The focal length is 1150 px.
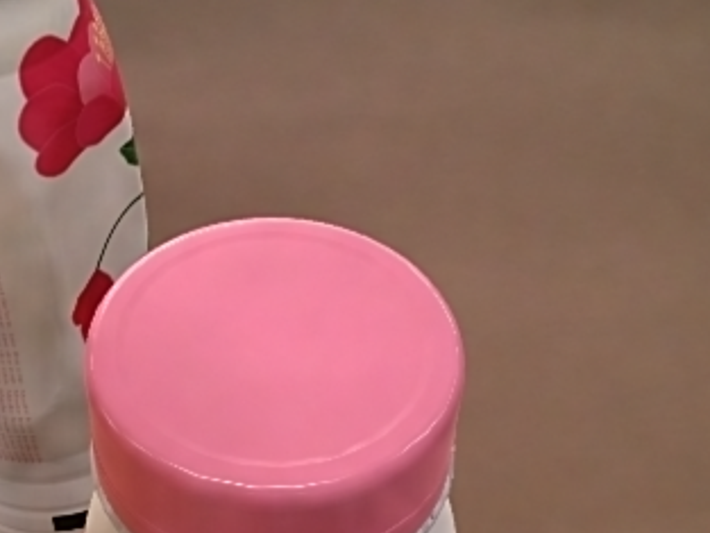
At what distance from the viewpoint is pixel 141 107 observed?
481 millimetres

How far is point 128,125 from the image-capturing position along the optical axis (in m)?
0.250

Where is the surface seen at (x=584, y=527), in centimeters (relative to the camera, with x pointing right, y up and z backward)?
(6.7, -7.7, -34.5)

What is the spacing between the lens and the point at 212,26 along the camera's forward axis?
0.527 metres

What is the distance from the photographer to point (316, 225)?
13.1 centimetres

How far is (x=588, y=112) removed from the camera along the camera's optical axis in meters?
0.493

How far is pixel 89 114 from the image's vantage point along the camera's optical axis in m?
0.235

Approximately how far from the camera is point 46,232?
23.6 centimetres

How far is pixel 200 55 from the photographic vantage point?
0.510 m

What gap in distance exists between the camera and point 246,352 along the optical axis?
11.7 cm

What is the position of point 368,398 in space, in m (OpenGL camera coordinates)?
(0.001, -0.013, -0.114)

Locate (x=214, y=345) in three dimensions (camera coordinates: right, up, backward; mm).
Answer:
(-15, -8, -118)

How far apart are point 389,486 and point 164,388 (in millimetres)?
24
